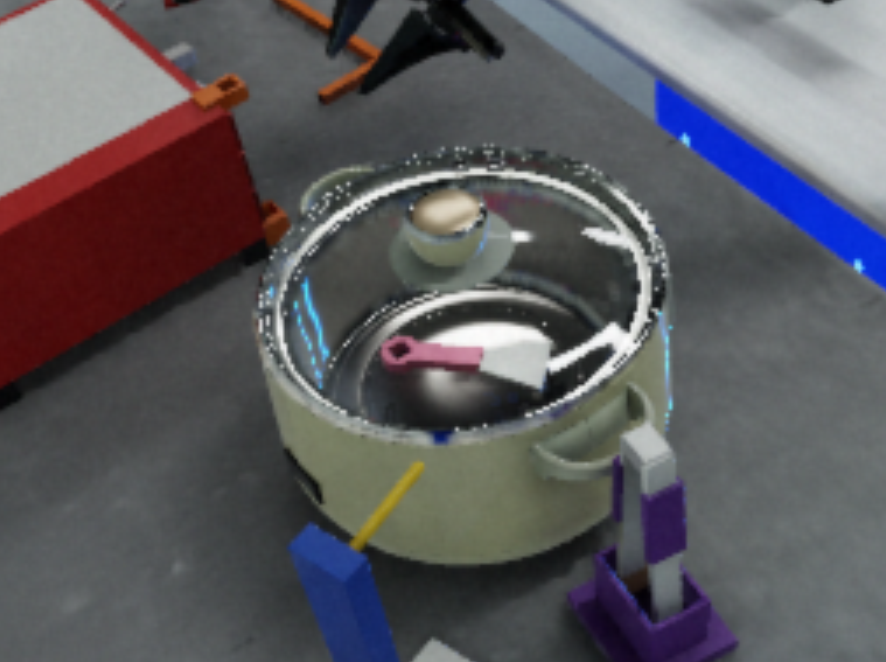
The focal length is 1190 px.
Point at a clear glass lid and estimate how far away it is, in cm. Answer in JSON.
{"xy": [411, 271], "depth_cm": 65.6}
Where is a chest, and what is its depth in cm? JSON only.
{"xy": [47, 155], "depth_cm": 82.5}
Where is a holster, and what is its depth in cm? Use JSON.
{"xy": [625, 632], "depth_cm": 67.0}
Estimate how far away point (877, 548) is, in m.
0.699
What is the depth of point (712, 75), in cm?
98.8
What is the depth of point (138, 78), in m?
0.868
